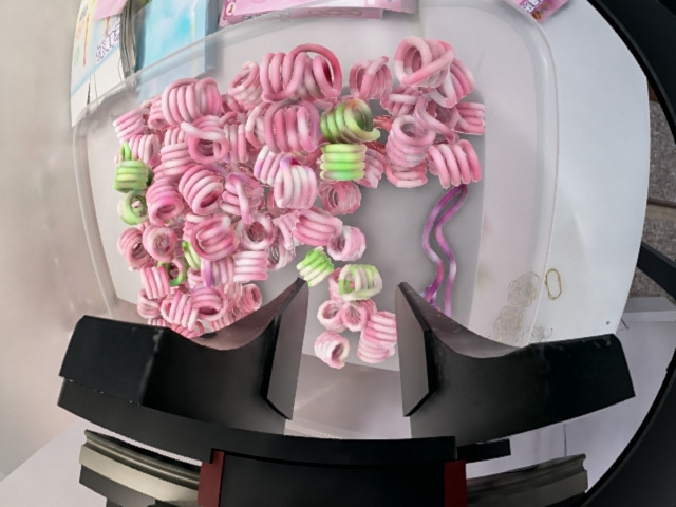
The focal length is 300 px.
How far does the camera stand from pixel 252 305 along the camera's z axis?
0.366m

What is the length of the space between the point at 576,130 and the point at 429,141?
163mm

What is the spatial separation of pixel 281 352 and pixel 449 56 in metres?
0.182

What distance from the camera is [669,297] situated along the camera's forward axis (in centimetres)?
64.4

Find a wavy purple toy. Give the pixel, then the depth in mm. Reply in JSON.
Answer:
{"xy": [426, 295], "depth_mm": 298}

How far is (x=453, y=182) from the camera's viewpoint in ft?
0.694

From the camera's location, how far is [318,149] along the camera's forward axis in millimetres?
238

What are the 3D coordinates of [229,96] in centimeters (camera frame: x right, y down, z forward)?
(-9.6, -14.0, 23.3)

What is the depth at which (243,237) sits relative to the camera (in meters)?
0.273

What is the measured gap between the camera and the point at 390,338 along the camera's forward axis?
0.909 feet

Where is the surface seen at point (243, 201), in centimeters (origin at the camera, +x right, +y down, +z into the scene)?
(-7.5, -4.2, 23.1)

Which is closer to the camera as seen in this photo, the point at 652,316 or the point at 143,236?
the point at 143,236

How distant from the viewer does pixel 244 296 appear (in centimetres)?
36.5

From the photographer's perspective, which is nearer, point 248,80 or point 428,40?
point 428,40

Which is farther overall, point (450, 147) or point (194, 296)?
point (194, 296)

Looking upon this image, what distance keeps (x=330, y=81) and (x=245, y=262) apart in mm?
170

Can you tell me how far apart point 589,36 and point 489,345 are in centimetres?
32.9

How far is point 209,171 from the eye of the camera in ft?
0.802

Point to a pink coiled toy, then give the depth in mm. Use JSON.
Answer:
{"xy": [200, 148], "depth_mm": 230}
